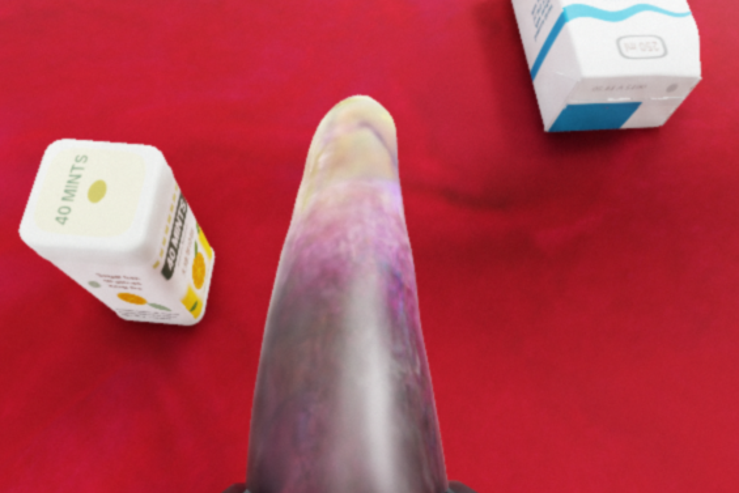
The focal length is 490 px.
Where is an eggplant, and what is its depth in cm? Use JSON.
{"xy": [359, 479], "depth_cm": 9.0}
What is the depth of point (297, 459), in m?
0.094
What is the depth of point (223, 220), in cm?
25.0
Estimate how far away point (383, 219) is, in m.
0.119
